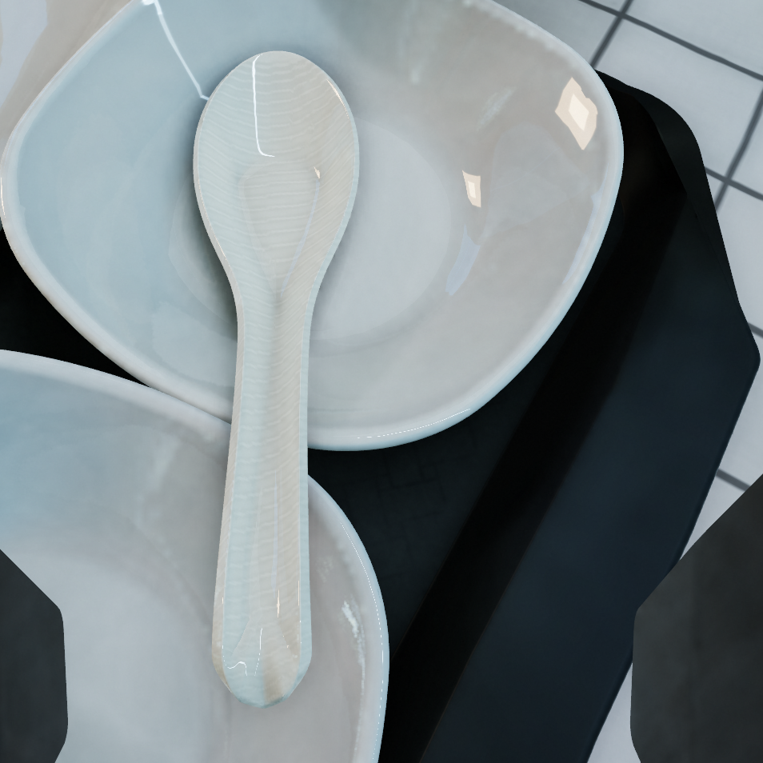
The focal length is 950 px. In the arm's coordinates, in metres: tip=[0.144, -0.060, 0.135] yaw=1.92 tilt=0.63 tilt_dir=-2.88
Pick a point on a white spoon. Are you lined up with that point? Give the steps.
White spoon: at (303, 174)
Spot straight below the gripper: (327, 722)
Error right in the image ≈ -0.009 m
Error up in the image ≈ 0.126 m
Image right, in the arm's axes = (cos(yaw), sin(yaw)) = (cos(1.92), sin(1.92)) = (-0.342, 0.940)
Image up, in the arm's axes = (-sin(yaw), cos(yaw)) = (-0.940, -0.342)
Move = error right × image right + error up × image up = -0.009 × (-0.342, 0.940) + 0.126 × (-0.940, -0.342) = (-0.115, -0.052) m
Target = tip + move = (0.144, -0.060) + (-0.115, -0.052) = (0.029, -0.112) m
Distance to move = √((-0.115)² + (-0.052)²) = 0.126 m
Lined up (within 0.02 m)? 0.126 ≥ 0.02, so no
